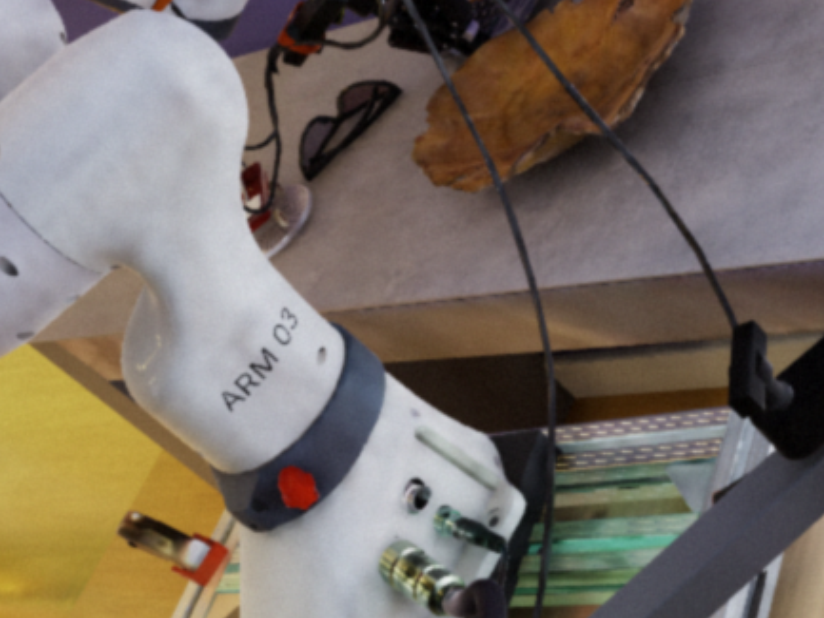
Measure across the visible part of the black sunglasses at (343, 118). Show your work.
Actual size ≈ 12.6 cm
Edges: (298, 162), (385, 80)
Apparent size = √((385 − 298)² + (162 − 80)²) = 120 px
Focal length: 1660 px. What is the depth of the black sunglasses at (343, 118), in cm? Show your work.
Distance from the camera = focal length × actual size / apparent size = 1660 × 12.6 / 120 = 174.3 cm
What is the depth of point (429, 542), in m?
1.013
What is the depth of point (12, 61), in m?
0.970
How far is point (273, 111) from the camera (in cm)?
168.4
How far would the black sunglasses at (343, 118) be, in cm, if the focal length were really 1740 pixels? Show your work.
Distance from the camera = focal length × actual size / apparent size = 1740 × 12.6 / 120 = 182.7 cm
